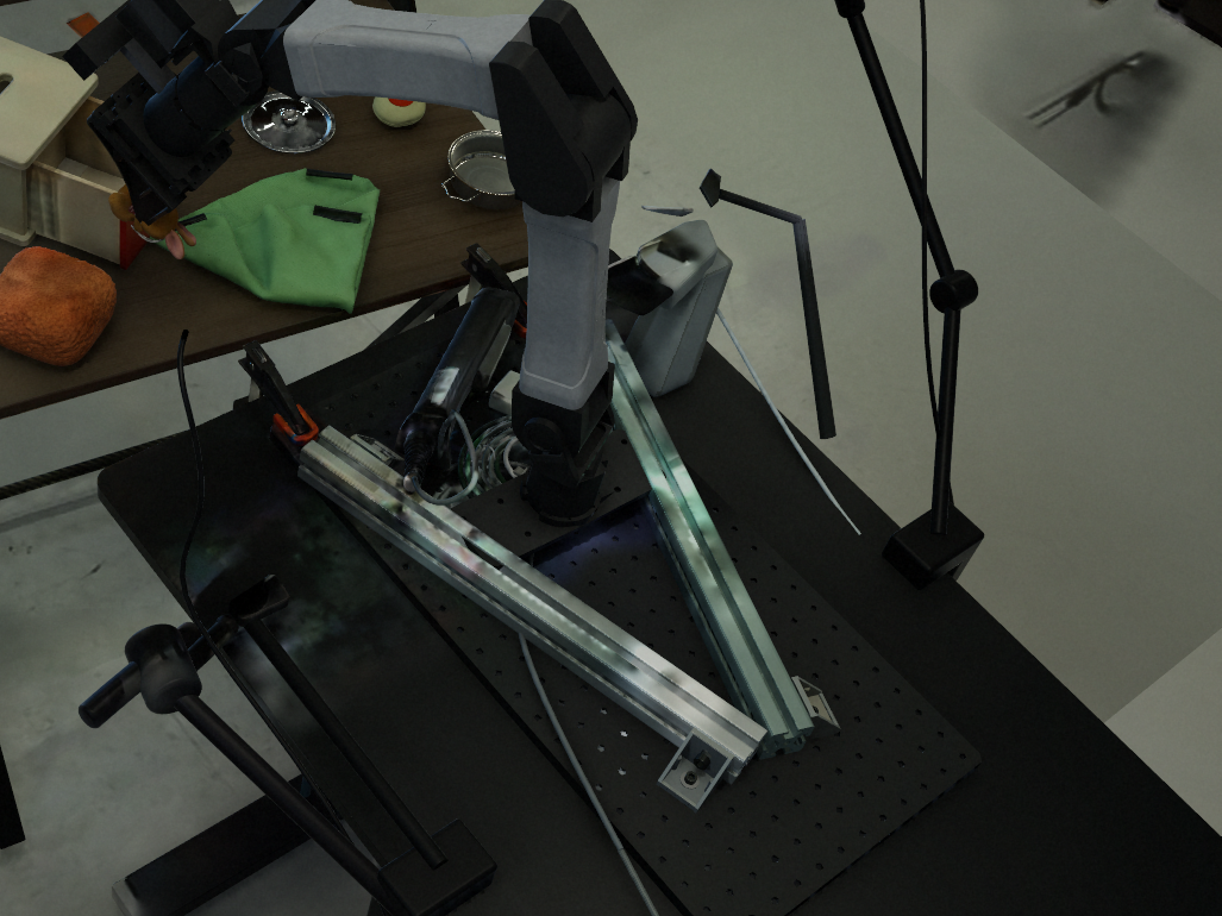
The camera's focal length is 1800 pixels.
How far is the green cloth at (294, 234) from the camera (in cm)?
180.0
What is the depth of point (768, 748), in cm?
146.5
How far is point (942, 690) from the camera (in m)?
1.559
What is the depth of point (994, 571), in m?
2.580
